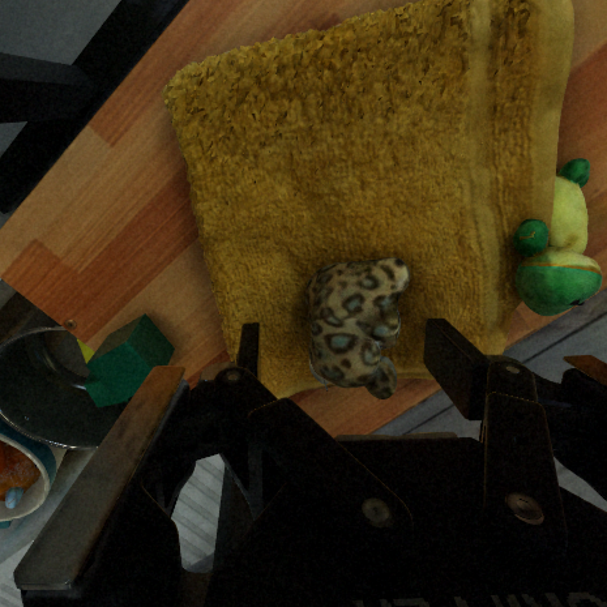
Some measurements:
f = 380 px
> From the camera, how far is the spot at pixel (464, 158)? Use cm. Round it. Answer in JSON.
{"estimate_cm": 17}
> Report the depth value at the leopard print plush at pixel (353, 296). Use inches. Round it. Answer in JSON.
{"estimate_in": 7}
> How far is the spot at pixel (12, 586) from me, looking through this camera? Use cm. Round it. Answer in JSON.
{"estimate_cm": 34}
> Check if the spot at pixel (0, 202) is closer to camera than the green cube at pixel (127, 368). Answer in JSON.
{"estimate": false}
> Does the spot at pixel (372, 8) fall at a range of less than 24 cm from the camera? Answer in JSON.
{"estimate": true}
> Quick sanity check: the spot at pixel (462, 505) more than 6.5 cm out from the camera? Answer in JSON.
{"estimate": true}
